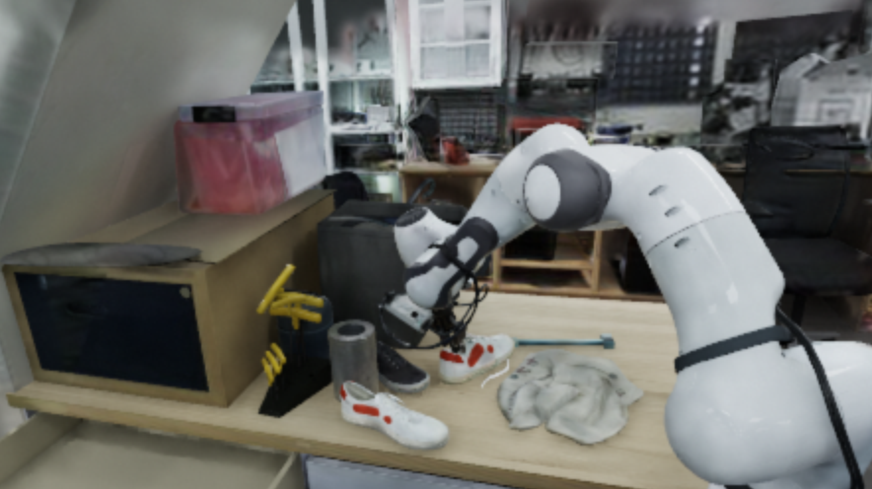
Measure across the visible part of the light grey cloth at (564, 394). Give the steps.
Real size ≈ 25.4 cm
Edge pixels: (503, 381), (627, 409)
Apparent size = sqrt((627 - 503)^2 + (409 - 381)^2) = 127 px
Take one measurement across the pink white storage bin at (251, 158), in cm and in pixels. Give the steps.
Real size ≈ 23.5 cm
Edge pixels: (246, 120), (256, 214)
Apparent size = sqrt((256 - 246)^2 + (214 - 120)^2) = 95 px
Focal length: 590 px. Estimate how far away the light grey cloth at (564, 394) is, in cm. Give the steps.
Depth = focal length * real size / apparent size = 590 * 25.4 / 127 = 118.0 cm
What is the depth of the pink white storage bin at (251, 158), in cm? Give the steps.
Depth = focal length * real size / apparent size = 590 * 23.5 / 95 = 145.9 cm
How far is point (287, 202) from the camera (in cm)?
166.6
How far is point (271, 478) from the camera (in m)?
1.31
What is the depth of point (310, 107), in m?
1.76
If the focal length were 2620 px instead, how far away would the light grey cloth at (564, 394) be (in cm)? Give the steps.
Depth = focal length * real size / apparent size = 2620 * 25.4 / 127 = 524.0 cm
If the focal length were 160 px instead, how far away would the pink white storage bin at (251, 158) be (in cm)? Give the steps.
Depth = focal length * real size / apparent size = 160 * 23.5 / 95 = 39.6 cm
